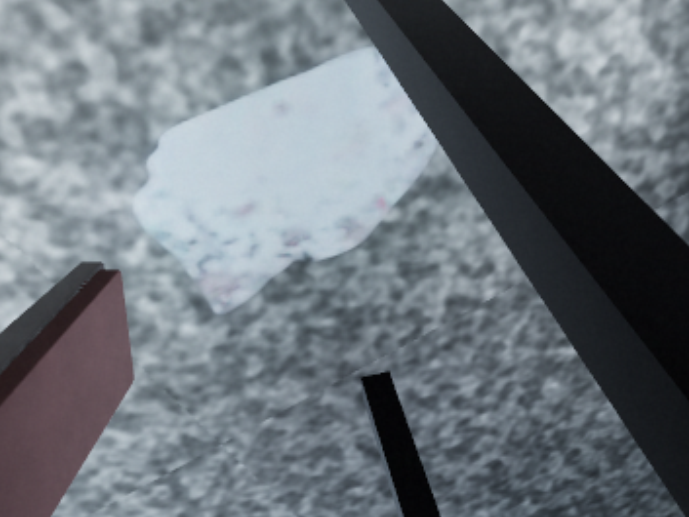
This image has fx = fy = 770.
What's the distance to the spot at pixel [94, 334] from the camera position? 108 millimeters
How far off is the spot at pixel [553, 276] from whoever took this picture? 331 millimeters
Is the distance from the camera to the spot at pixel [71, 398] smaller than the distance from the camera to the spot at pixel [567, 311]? yes
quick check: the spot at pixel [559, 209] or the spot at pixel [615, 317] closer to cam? the spot at pixel [615, 317]
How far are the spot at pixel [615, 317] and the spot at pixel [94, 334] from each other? 216 millimeters
